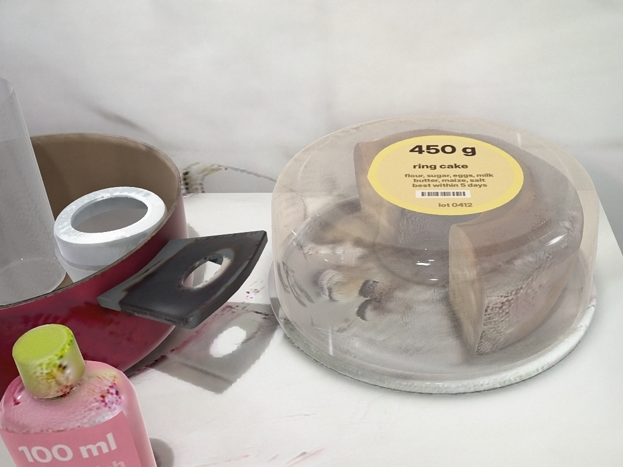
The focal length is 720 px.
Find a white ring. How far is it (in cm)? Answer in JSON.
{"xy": [72, 248], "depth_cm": 39.8}
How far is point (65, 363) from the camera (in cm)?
26.2
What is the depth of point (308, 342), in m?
0.40
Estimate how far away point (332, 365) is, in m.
0.39
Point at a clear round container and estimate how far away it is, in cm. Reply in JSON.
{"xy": [422, 387], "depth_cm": 37.6}
